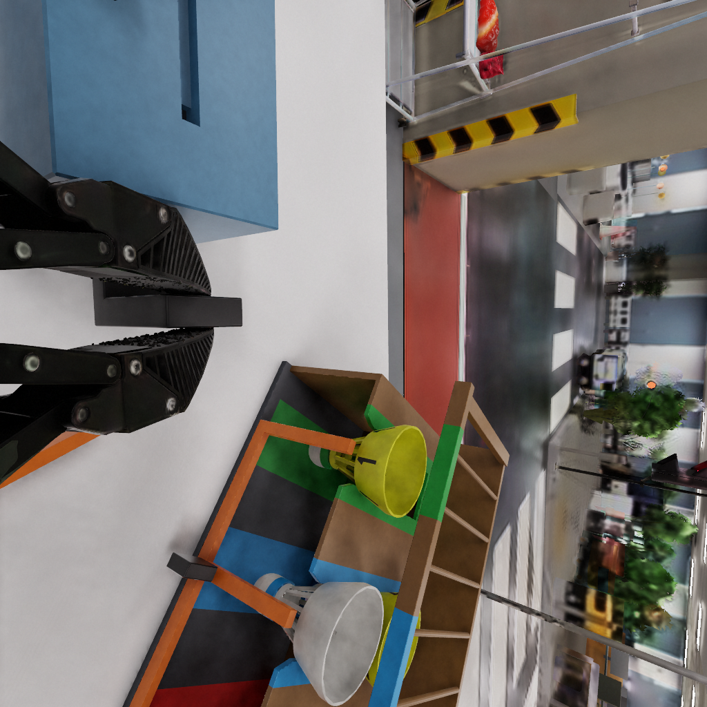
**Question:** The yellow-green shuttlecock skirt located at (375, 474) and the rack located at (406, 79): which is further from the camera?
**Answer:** The rack is the farther one.

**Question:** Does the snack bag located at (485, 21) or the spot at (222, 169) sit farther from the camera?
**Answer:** The snack bag located at (485, 21), by depth.

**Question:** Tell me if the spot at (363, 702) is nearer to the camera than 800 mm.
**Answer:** yep

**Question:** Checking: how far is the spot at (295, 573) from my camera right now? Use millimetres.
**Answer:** I'd say 399 mm.

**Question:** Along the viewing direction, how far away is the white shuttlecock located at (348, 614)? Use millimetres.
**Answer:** Roughly 289 mm from the viewpoint.

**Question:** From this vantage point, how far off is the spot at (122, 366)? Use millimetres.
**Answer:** I'd estimate 123 mm.

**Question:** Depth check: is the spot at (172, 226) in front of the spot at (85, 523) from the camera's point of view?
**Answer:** yep

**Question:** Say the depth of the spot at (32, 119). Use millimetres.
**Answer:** Estimated at 145 mm.

